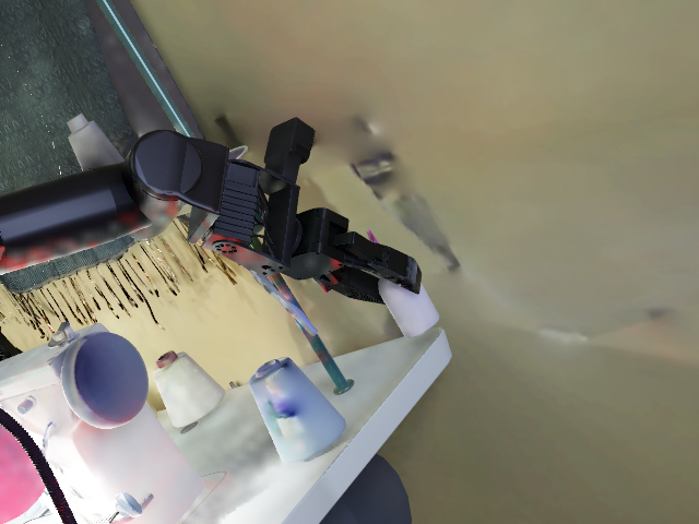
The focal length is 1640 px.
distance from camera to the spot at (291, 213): 176 cm
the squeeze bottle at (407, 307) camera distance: 186 cm
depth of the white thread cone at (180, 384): 209 cm
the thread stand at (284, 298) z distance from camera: 185 cm
